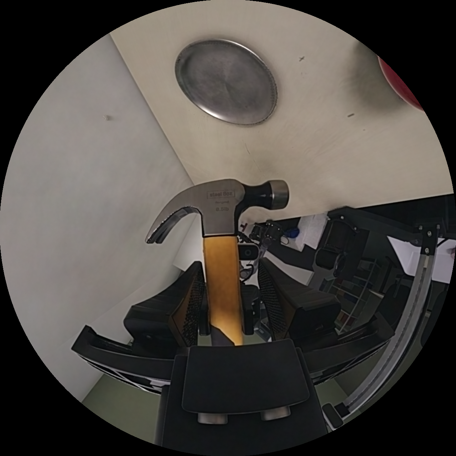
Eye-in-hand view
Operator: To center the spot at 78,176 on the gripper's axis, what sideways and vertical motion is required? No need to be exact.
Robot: 38 cm to the left and 10 cm up, then it's aligned.
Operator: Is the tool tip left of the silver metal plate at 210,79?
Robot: Nope.
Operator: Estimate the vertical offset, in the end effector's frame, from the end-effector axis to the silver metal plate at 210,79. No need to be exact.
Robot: The up/down move of the end effector in its own frame that lines it up with the silver metal plate at 210,79 is 26 cm up.
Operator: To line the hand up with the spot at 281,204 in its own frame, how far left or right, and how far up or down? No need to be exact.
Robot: The sideways and vertical offset from the gripper's axis to the spot at 281,204 is 4 cm to the right and 5 cm up.
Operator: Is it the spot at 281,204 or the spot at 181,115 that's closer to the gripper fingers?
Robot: The spot at 281,204 is the closer one.
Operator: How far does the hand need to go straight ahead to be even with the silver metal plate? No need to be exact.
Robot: About 18 cm, forward only.
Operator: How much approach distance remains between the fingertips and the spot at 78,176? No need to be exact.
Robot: Estimated 19 cm.
